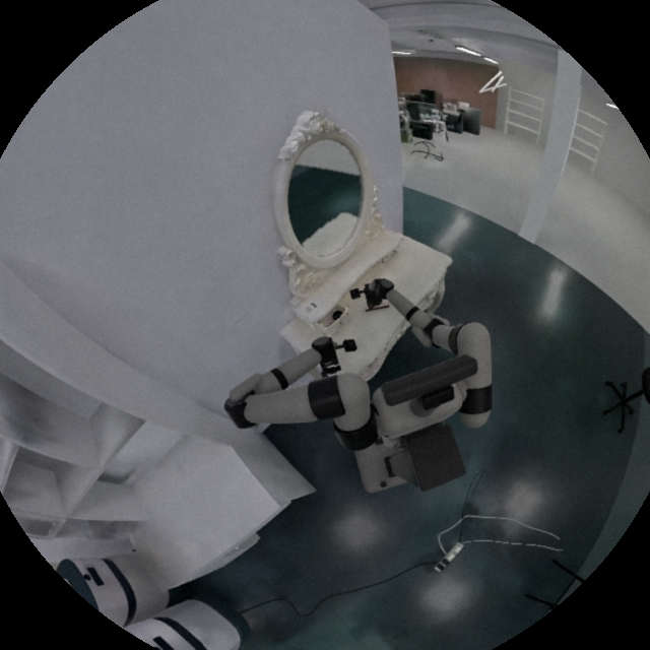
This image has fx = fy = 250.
The distance of the surface at column 293, row 573 from the surface at column 469, row 514 is about 1275 millimeters.
distance from the surface at column 530, row 447 to the surface at column 374, row 598 is roughly 1540 millimeters
Comparing the surface at column 481, row 379 and the surface at column 469, row 514, the more distant object is the surface at column 469, row 514.
Comparing how far the surface at column 374, row 598 and the surface at column 530, row 447 are from the camera, the nearer is the surface at column 374, row 598.
The distance from the camera to the surface at column 348, row 212 comes out to 1142 millimeters.
The distance from the camera to the surface at column 293, row 573 comes out to 1128 millimeters.
